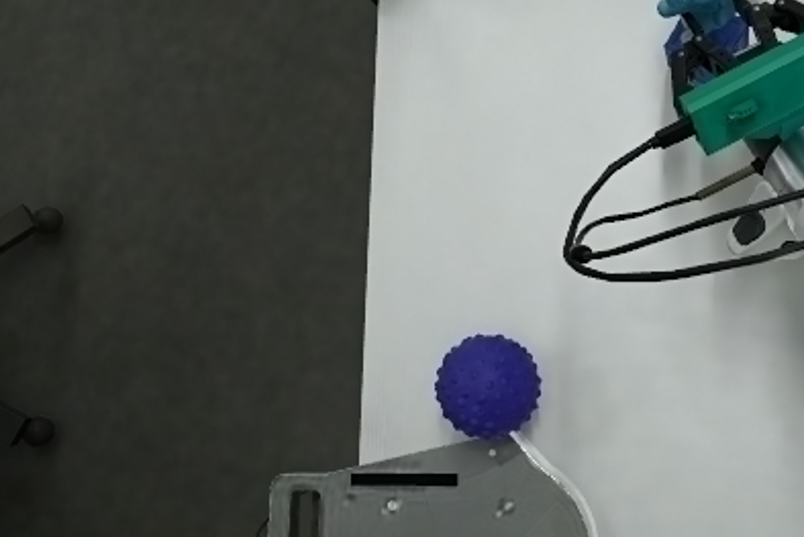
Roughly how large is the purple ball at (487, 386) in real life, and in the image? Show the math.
Actual span ≈ 8.2 cm
Edges: (479, 437), (496, 335)
Apparent span = √((496 - 479)² + (437 - 335)²) = 103 px
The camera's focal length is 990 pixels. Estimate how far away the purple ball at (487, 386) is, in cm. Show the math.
Depth = focal length · actual span / apparent span = 990 · 8.2 / 103 = 78.8 cm
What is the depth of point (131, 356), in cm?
174.0
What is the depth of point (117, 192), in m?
1.82
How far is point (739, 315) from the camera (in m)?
0.83
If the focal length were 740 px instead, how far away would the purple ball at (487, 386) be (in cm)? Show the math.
Depth = focal length · actual span / apparent span = 740 · 8.2 / 103 = 58.9 cm
